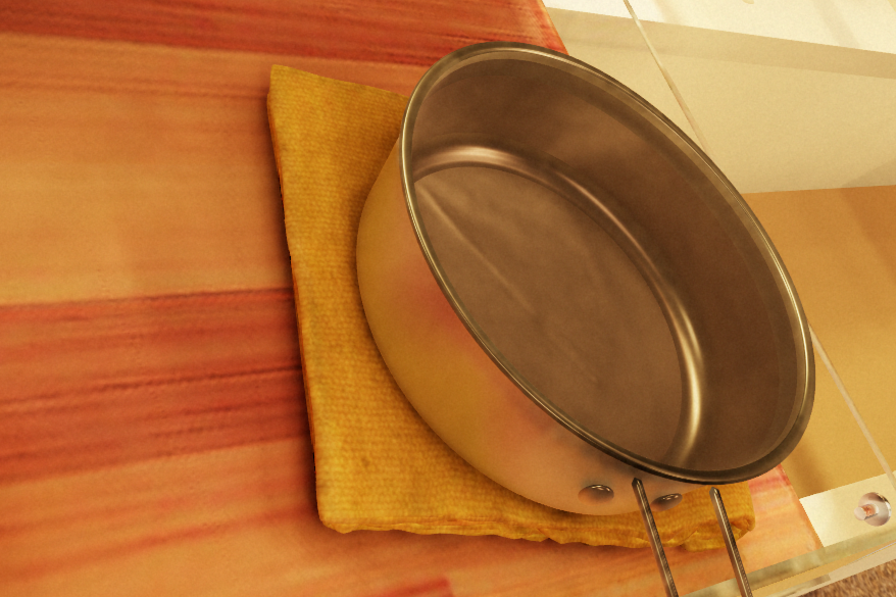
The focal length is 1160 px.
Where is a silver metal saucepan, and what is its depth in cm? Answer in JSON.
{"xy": [575, 325], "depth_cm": 24.2}
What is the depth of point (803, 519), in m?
0.262
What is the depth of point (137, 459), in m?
0.184
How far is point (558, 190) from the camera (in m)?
0.264
